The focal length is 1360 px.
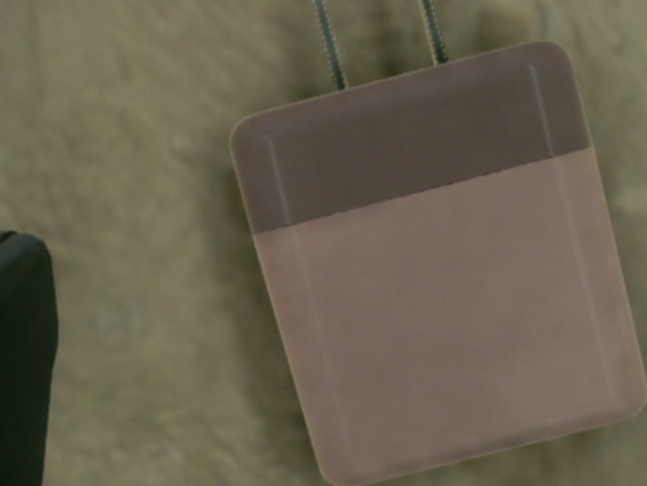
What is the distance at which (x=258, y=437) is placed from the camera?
186mm

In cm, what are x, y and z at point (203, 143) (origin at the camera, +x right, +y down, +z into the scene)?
(-1.6, -1.4, 18.5)

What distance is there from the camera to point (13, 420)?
0.110m

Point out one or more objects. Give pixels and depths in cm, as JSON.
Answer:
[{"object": "pink plug", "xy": [424, 228], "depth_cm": 15.6}]

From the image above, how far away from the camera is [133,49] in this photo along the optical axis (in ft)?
0.607

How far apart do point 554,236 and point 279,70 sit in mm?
49

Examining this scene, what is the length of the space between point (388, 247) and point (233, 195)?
0.117ft

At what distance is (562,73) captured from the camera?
0.511 ft

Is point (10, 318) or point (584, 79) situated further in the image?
point (584, 79)

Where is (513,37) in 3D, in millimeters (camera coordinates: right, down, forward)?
(25, -28, 182)

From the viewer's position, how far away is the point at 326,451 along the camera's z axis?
159 mm

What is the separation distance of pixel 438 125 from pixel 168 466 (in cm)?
6.4

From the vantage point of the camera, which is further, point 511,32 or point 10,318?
point 511,32

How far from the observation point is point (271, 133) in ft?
0.514

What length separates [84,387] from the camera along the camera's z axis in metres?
0.187

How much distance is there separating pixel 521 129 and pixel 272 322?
0.049 meters

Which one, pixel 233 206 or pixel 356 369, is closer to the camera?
pixel 356 369

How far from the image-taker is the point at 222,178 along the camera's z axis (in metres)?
0.185
